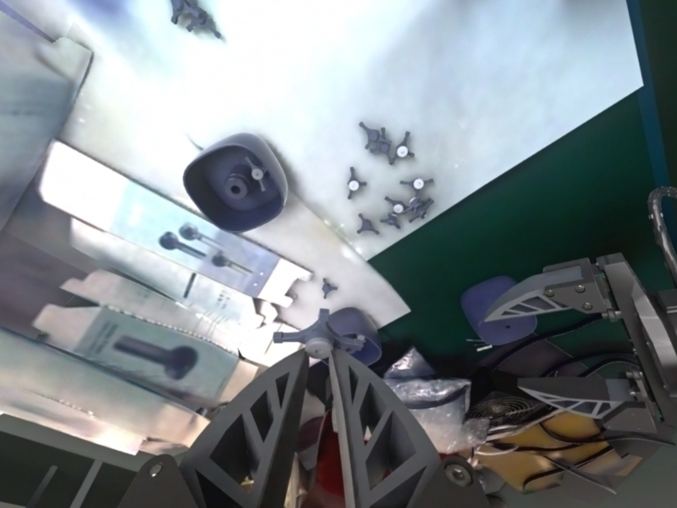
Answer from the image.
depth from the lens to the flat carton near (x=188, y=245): 36cm.
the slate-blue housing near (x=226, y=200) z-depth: 34cm.
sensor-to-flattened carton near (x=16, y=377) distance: 34cm.
